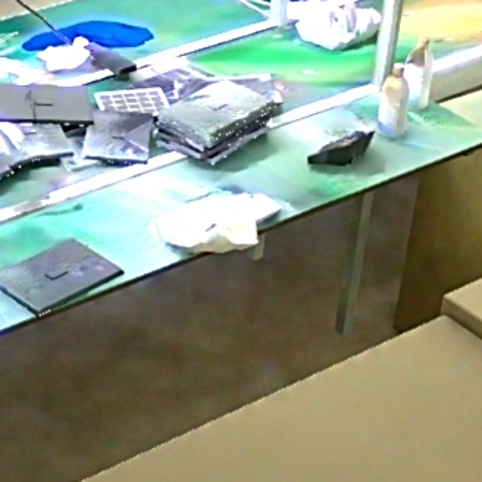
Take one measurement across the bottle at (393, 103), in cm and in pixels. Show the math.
Physical size ≈ 18.2 cm
Opposite edges: (389, 137), (400, 63)
Size in pixels = √((400 − 389)² + (137 − 63)²) = 75 px
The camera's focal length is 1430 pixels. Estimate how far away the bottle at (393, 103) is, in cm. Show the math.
Distance from the camera = focal length × physical size ÷ size in pixels = 1430 × 18.2 ÷ 75 = 347.0 cm
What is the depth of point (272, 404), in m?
2.133
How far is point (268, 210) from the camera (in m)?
3.142
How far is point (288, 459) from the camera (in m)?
2.037
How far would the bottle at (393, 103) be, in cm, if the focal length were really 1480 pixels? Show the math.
Distance from the camera = focal length × physical size ÷ size in pixels = 1480 × 18.2 ÷ 75 = 359.1 cm
